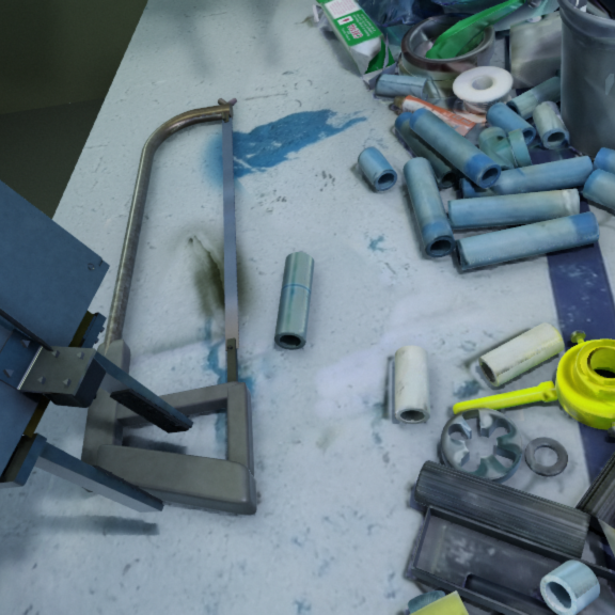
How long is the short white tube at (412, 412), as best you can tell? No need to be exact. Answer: The object referred to as the short white tube at (412, 412) is roughly 5 cm long.
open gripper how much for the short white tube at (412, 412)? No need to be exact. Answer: The short white tube at (412, 412) is roughly 2 cm across.
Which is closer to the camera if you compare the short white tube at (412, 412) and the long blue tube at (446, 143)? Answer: Between the short white tube at (412, 412) and the long blue tube at (446, 143), the one closer to the camera is the short white tube.
